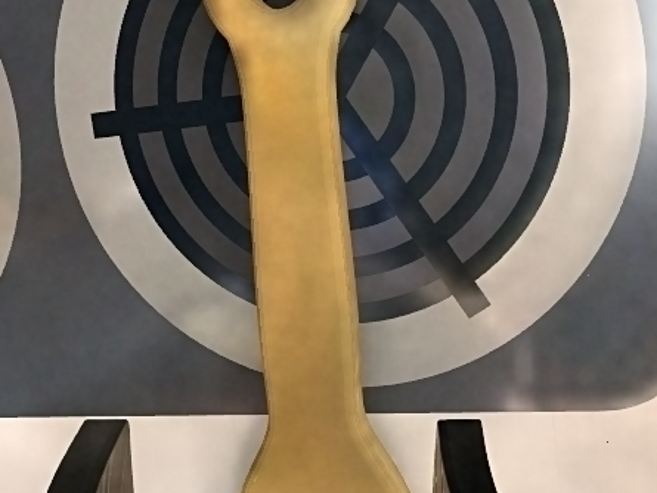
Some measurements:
(1) How far into the scene is pixel 310,68, counting from the camera in cm? Round it.
Solution: roughly 19 cm
(2) depth from camera for pixel 304,164
I need it in cm. Round it.
Solution: roughly 19 cm
(3) At what distance from the camera does pixel 83,433 appear in cm? Round it.
Solution: roughly 15 cm
